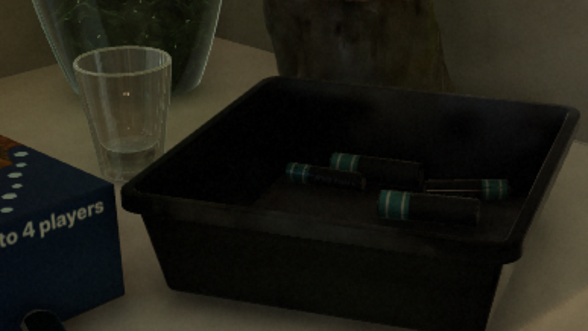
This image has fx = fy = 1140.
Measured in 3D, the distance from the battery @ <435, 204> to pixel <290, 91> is 0.115 m.
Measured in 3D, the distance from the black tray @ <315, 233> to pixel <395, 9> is 0.208 m.
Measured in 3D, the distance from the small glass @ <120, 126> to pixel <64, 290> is 0.144 m.
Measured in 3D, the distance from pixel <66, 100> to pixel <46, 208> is 0.297 m.
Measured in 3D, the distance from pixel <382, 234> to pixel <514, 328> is 0.078 m.
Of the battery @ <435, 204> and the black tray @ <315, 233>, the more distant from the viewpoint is the battery.
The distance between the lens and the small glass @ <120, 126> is 0.607 m.
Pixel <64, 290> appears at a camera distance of 0.482 m.
